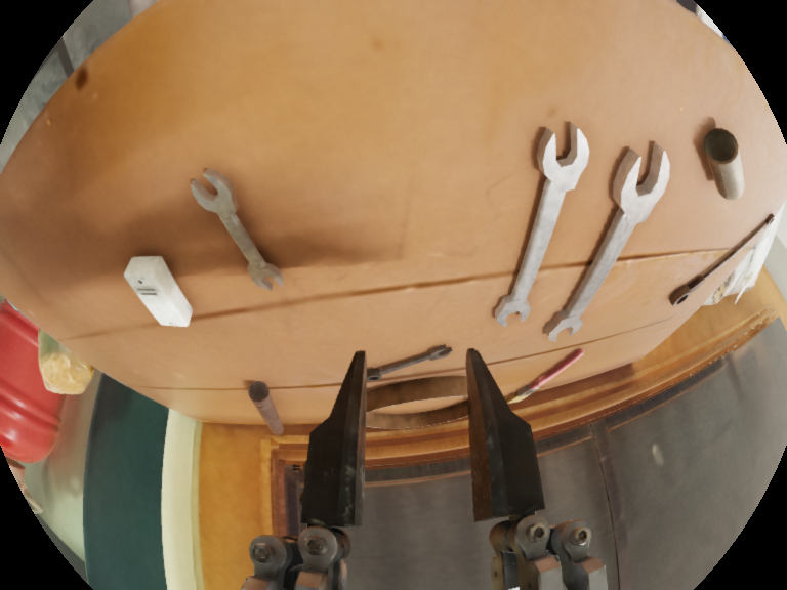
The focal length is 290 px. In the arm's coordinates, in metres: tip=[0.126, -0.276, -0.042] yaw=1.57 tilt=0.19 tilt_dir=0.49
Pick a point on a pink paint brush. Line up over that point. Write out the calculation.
Pink paint brush: at (540, 381)
Going straight down, the gripper lands at: (402, 259)
Gap right in the picture ≈ 0.182 m
Gap up in the picture ≈ -0.229 m
Picture right, in the arm's axes = (cos(yaw), sin(yaw)) = (cos(1.57), sin(1.57)) = (0.001, 1.000)
Picture up, in the arm's axes = (-sin(yaw), cos(yaw)) = (-1.000, 0.001)
Move = gap right · picture right + gap up · picture up = 0.182 · (0.001, 1.000) + (-0.229) · (-1.000, 0.001) = (0.229, 0.182) m
Goal = tip + move = (0.126, -0.276) + (0.229, 0.182) = (0.355, -0.094) m
Distance to move = √(0.229² + 0.182²) = 0.293 m
Lined up already (within 0.02 m)? 0.293 ≥ 0.02, so no
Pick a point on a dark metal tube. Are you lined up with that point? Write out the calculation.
Dark metal tube: at (264, 404)
Going straight down, the gripper lands at: (402, 259)
Gap right in the picture ≈ -0.130 m
Gap up in the picture ≈ -0.163 m
Picture right, in the arm's axes = (cos(yaw), sin(yaw)) = (cos(1.57), sin(1.57)) = (0.001, 1.000)
Picture up, in the arm's axes = (-sin(yaw), cos(yaw)) = (-1.000, 0.001)
Move = gap right · picture right + gap up · picture up = -0.130 · (0.001, 1.000) + (-0.163) · (-1.000, 0.001) = (0.163, -0.130) m
Goal = tip + move = (0.126, -0.276) + (0.163, -0.130) = (0.289, -0.406) m
Distance to move = √(0.163² + (-0.130)²) = 0.208 m
Lined up (within 0.02 m)? 0.208 ≥ 0.02, so no
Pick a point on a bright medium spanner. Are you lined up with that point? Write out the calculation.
Bright medium spanner: at (545, 221)
Going straight down, the gripper lands at: (402, 259)
Gap right in the picture ≈ 0.063 m
Gap up in the picture ≈ 0.026 m
Picture right, in the arm's axes = (cos(yaw), sin(yaw)) = (cos(1.57), sin(1.57)) = (0.001, 1.000)
Picture up, in the arm's axes = (-sin(yaw), cos(yaw)) = (-1.000, 0.001)
Move = gap right · picture right + gap up · picture up = 0.063 · (0.001, 1.000) + 0.026 · (-1.000, 0.001) = (-0.026, 0.063) m
Goal = tip + move = (0.126, -0.276) + (-0.026, 0.063) = (0.100, -0.213) m
Distance to move = √((-0.026)² + 0.063²) = 0.068 m
Lined up (within 0.02 m)? 0.068 ≥ 0.02, so no
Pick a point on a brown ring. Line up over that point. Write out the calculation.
Brown ring: at (460, 386)
Going straight down, the gripper lands at: (402, 259)
Gap right in the picture ≈ 0.060 m
Gap up in the picture ≈ -0.171 m
Picture right, in the arm's axes = (cos(yaw), sin(yaw)) = (cos(1.57), sin(1.57)) = (0.001, 1.000)
Picture up, in the arm's axes = (-sin(yaw), cos(yaw)) = (-1.000, 0.001)
Move = gap right · picture right + gap up · picture up = 0.060 · (0.001, 1.000) + (-0.171) · (-1.000, 0.001) = (0.171, 0.060) m
Goal = tip + move = (0.126, -0.276) + (0.171, 0.060) = (0.297, -0.216) m
Distance to move = √(0.171² + 0.060²) = 0.181 m
Lined up already (within 0.02 m)? 0.181 ≥ 0.02, so no
